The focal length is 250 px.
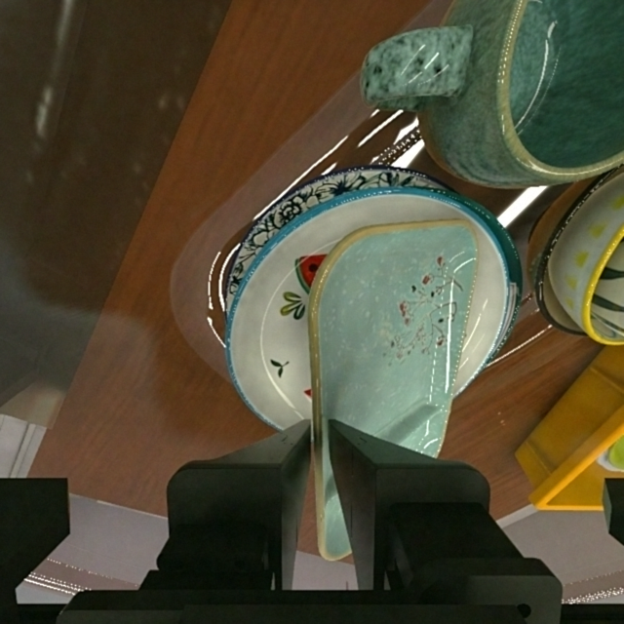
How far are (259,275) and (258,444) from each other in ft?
0.298

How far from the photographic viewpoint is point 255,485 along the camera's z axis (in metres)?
0.062

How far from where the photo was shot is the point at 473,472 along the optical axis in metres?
0.061

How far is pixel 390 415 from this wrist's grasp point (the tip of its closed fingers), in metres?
0.072

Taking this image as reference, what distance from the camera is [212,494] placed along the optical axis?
2.43 inches

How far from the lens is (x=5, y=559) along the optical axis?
0.040 metres

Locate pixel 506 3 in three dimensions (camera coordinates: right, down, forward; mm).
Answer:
(65, -102, 82)

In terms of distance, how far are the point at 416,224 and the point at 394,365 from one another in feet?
0.300

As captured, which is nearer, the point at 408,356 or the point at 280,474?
the point at 280,474

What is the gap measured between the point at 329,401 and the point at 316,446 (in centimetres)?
2.4

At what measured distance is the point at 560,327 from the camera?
0.171 m

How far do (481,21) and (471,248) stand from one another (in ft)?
0.331

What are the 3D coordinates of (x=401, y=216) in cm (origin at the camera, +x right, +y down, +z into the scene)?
(5.3, -5.7, 14.7)

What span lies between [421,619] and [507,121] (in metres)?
0.145

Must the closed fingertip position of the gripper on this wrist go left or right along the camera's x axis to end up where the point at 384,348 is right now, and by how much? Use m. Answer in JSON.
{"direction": "right", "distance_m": 0.040}

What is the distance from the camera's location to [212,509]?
0.062 metres

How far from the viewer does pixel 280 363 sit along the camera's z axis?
0.607 feet

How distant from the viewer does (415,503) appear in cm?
6.1

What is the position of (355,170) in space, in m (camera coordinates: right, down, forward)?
(0.026, -0.086, 0.149)

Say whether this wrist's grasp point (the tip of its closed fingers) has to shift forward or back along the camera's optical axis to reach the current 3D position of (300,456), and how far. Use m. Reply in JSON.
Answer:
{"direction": "back", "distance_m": 0.043}

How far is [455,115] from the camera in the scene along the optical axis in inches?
4.32

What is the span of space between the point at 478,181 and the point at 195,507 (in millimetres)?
185

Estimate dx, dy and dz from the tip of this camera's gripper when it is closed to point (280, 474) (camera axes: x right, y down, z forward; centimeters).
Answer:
(-1.3, -2.1, -7.2)

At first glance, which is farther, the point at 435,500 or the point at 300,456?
the point at 300,456

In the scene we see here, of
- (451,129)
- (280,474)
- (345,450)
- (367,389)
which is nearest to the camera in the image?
(280,474)

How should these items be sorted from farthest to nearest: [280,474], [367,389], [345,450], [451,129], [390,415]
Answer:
1. [390,415]
2. [367,389]
3. [451,129]
4. [345,450]
5. [280,474]
